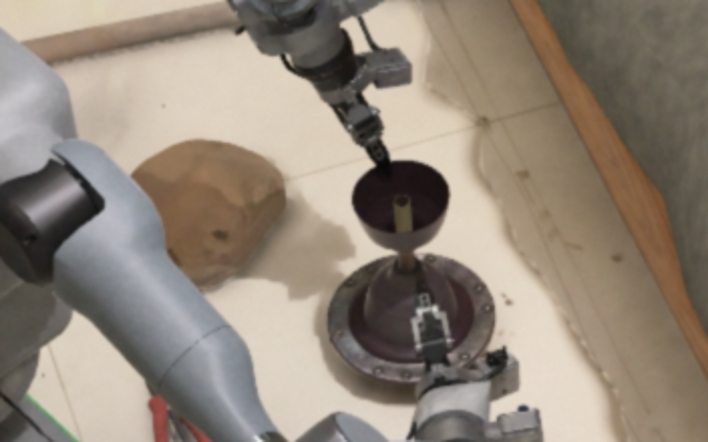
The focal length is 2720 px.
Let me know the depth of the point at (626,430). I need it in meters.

~3.1 m

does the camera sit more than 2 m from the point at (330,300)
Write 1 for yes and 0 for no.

1

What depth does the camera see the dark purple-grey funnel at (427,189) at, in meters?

~3.1 m

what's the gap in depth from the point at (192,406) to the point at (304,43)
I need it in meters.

~0.6 m

